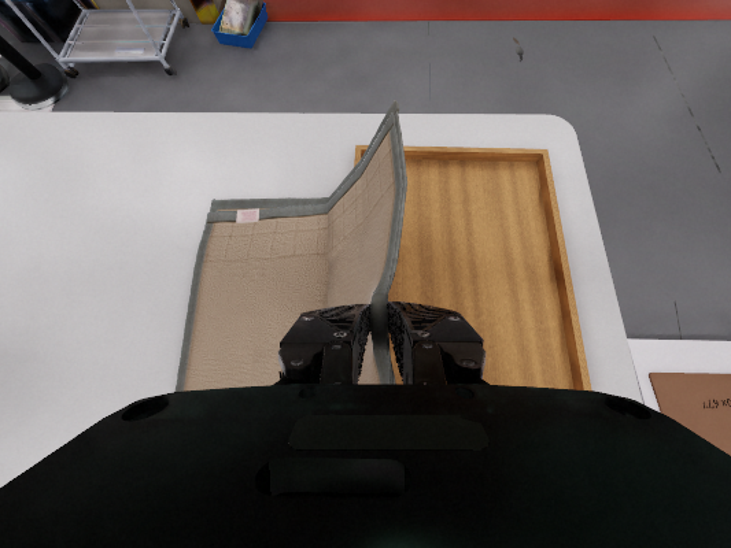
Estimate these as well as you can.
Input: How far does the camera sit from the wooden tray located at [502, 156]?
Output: 405 mm.
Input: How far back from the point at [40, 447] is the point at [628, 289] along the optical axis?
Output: The point at [628, 289] is 799 mm farther back.
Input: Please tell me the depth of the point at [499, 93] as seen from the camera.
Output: Maybe 1501 mm.
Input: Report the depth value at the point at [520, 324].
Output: Looks like 340 mm.
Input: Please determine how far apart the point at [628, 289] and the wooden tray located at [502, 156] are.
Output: I'd say 1132 mm.
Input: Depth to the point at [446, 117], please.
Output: 453 mm or so.
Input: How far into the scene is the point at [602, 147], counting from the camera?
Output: About 1360 mm from the camera.
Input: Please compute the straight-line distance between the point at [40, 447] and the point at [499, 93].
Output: 1905 mm or so.
